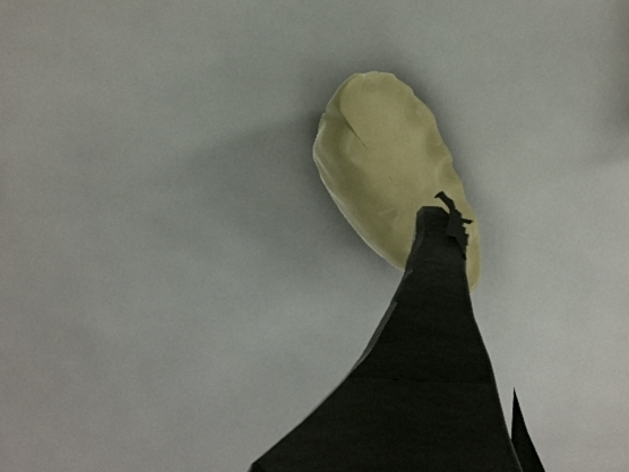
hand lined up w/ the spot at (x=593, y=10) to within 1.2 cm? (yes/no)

No.

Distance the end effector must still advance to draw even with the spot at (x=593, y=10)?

About 6.9 cm along the axis.

